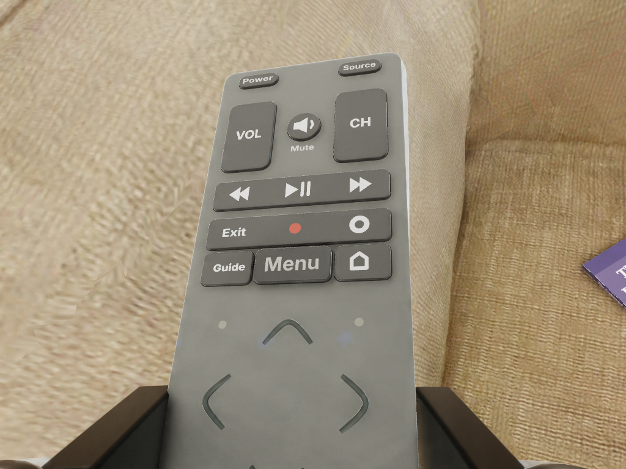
What's the range from the camera to the surface at (338, 355)? I need it in cm. A rough figure will do. Number only.
8
Is the surface at (549, 256) located more distant from the camera compared to the surface at (63, 408)? (Y/N)
Y
Measure the straight-line distance from the surface at (127, 290) to the surface at (296, 228). I need it in cm. A rough figure will do. Number only.
15
Which is the far one, the surface at (296, 228) or the surface at (496, 448)?
surface at (296, 228)
what is distance between the surface at (63, 408) and the surface at (496, 448)
I need it in cm. A rough figure will do. Number only.
20
the surface at (127, 290) further than 35 cm from cam
(Y/N)
N
dist the surface at (338, 355) to the surface at (187, 425)? I need it in cm. A rough figure will do. Number only.
3
